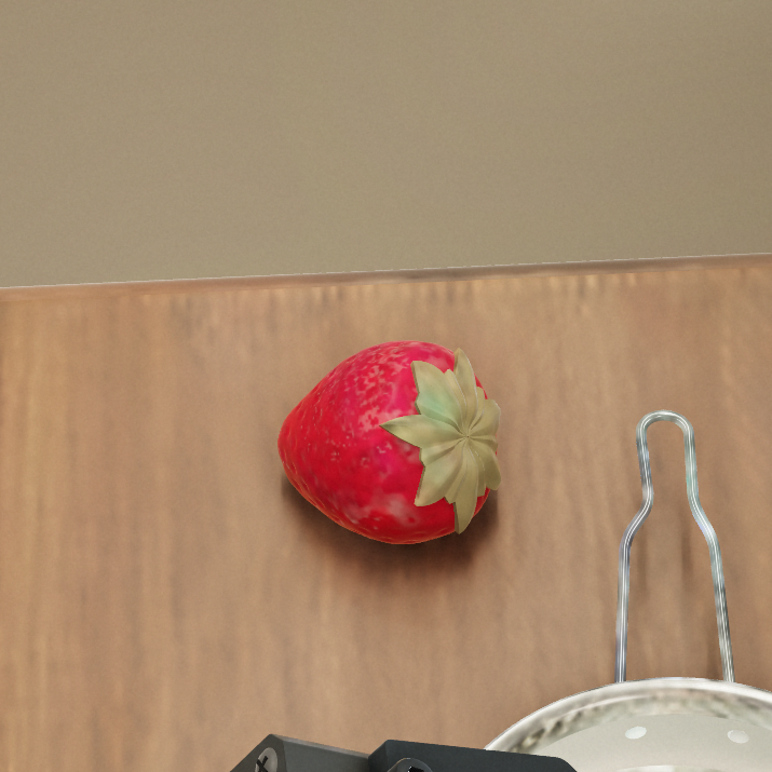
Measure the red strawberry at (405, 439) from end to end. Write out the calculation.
Physical size ≈ 4.1 cm
Edges: (330, 519), (472, 370)
Size in pixels = √((472 - 330)² + (519 - 370)²) = 206 px
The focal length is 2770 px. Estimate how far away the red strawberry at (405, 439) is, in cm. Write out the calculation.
Distance = focal length × physical size / size in pixels = 2770 × 4.1 / 206 = 55.1 cm
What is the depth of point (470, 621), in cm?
54.9
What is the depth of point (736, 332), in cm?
59.5
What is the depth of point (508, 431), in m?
0.580
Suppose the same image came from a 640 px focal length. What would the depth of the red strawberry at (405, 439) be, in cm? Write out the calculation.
Distance = focal length × physical size / size in pixels = 640 × 4.1 / 206 = 12.7 cm
